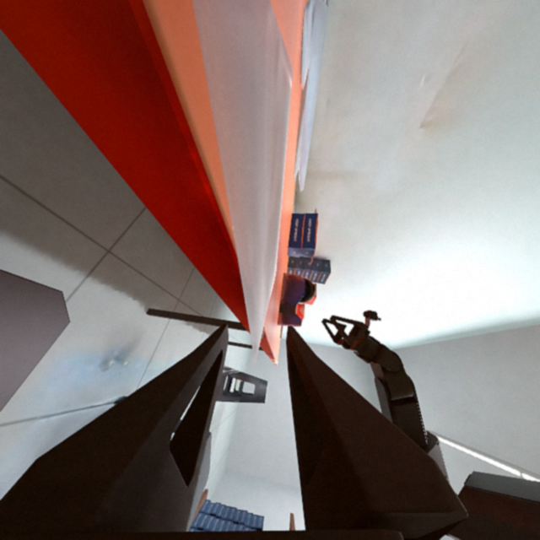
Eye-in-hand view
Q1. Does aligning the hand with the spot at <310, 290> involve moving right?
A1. Yes

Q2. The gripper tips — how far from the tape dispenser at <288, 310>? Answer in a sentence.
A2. From the fingertips, the distance to the tape dispenser comes to 0.384 m.

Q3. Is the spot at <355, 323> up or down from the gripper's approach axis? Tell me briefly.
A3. Go down.

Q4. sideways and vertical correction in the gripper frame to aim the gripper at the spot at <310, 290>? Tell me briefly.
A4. You'd move 0.142 m to the right and 0.196 m down.

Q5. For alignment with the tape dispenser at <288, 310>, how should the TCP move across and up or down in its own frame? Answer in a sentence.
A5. The gripper should go 0.066 m to the right and 0.226 m down.

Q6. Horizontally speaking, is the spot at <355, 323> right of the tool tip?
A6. Yes

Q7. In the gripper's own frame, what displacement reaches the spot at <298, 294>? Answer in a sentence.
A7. Move the gripper 0.099 m to the right, 0.192 m down and 0.338 m forward.

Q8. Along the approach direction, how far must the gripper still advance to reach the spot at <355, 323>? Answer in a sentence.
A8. Ignoring sideways offset, the spot at <355, 323> is ahead of the fingertips along the gripper's axis by 0.244 m.

